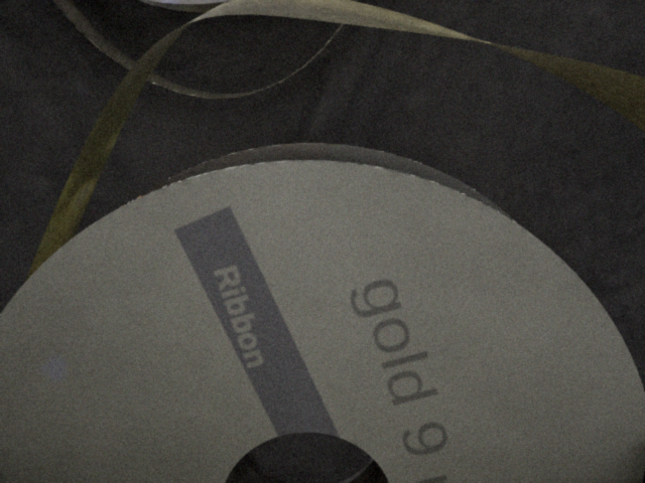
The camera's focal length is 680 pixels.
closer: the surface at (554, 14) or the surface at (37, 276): the surface at (37, 276)
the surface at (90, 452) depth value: 77 millimeters
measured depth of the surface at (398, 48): 156 millimeters
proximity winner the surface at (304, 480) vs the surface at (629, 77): the surface at (629, 77)
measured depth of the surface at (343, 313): 73 millimeters
